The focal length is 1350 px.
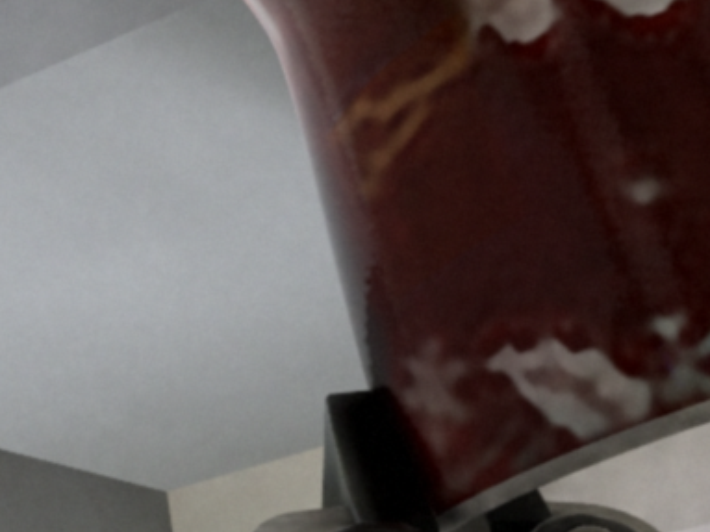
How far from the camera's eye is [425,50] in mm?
150

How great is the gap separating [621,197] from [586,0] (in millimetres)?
22

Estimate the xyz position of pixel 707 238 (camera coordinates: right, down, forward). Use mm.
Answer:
(33, -3, 130)

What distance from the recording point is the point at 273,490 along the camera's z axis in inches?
21.84

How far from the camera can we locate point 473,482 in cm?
13.8

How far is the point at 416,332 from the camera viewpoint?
0.490 feet

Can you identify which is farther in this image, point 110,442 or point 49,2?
point 110,442

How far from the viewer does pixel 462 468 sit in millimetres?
140

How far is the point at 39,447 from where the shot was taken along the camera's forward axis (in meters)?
0.477

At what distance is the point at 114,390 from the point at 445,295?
0.996ft

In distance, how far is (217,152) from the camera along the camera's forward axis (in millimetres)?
295

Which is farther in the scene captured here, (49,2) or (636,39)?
(49,2)

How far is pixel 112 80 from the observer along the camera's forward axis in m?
0.259

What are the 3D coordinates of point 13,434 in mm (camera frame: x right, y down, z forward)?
(-117, 58, 457)

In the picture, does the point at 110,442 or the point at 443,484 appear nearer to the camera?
the point at 443,484

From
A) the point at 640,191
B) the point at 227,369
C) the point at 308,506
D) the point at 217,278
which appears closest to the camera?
the point at 640,191

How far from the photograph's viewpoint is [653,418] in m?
0.125

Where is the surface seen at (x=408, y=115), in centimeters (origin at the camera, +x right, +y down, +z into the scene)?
(0.6, -1.7, 15.1)

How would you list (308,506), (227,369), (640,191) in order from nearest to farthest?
(640,191) → (227,369) → (308,506)

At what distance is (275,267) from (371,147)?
20.9 cm

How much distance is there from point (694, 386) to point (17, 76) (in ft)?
0.543

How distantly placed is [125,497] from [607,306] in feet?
1.421

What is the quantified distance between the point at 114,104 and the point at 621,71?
0.493ft
